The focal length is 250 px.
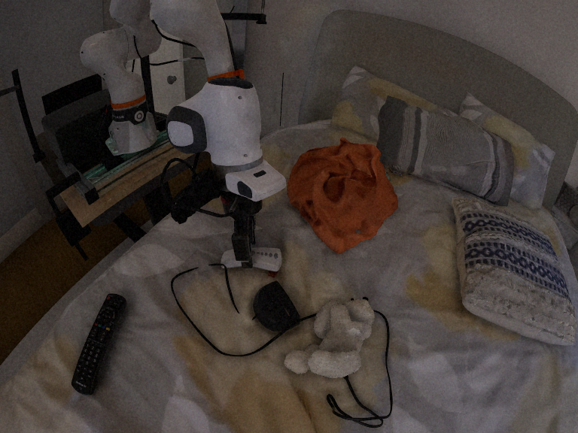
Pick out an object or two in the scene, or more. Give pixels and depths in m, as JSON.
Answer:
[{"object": "black tv remote control", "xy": [107, 315], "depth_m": 0.365}, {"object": "black half-round gadget", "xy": [277, 317], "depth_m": 0.432}, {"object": "grey striped pillow", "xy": [436, 134], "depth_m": 0.844}, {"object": "orange cloth", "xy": [321, 202], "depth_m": 0.573}, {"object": "teddy bear", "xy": [339, 317], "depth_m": 0.403}, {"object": "white remote control", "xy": [262, 259], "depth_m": 0.519}]

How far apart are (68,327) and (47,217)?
1688 millimetres

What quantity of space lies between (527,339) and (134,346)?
3.019 feet

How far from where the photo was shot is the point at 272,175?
39.0 centimetres

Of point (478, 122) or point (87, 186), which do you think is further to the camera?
point (478, 122)

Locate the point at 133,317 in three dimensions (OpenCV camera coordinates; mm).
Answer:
(-305, 198, 404)

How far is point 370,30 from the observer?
1.085 metres

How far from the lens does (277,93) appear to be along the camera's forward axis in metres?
1.715

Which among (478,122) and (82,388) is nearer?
(82,388)

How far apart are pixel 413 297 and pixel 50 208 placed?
2.248 meters

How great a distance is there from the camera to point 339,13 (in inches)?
43.90

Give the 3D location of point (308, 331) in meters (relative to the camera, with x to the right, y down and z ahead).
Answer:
(0.038, 0.219, 0.445)

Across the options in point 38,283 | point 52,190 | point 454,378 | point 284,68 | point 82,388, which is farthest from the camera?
point 284,68

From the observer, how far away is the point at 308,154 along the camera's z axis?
72.4cm

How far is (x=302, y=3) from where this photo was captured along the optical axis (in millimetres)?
1213

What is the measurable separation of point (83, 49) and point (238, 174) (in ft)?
1.914

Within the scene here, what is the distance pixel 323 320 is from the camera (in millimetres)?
428

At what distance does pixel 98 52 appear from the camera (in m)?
0.418
